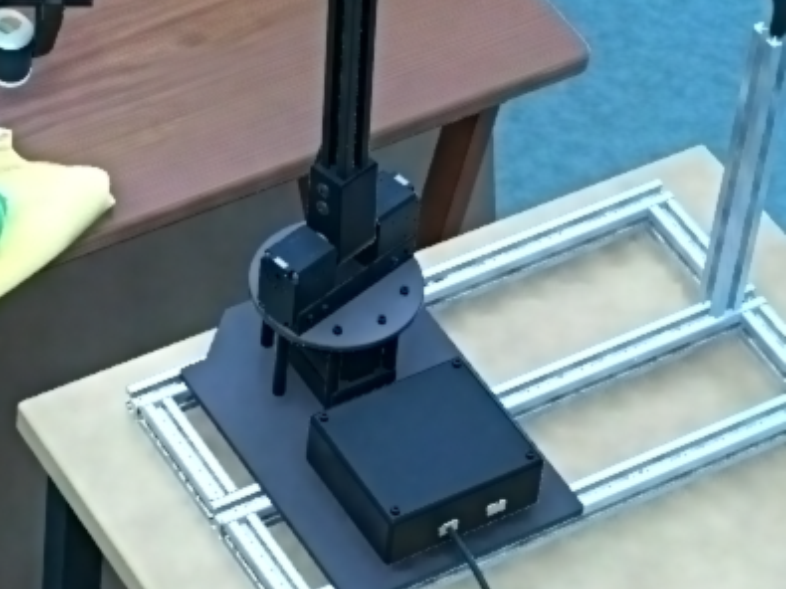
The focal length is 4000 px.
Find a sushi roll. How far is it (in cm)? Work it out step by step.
Position in the image: (2, 36)
Endpoints: (5, 85), (10, 10)
Size in the image = sqrt((10 - 5)**2 + (85 - 10)**2) = 75 px
Physical size ~ 4.8 cm
Distance = focal length * physical size / size in the image = 4000 * 4.8 / 75 = 256.0 cm
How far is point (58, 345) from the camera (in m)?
2.96
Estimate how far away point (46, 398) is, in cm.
239.7
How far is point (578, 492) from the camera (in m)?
2.33
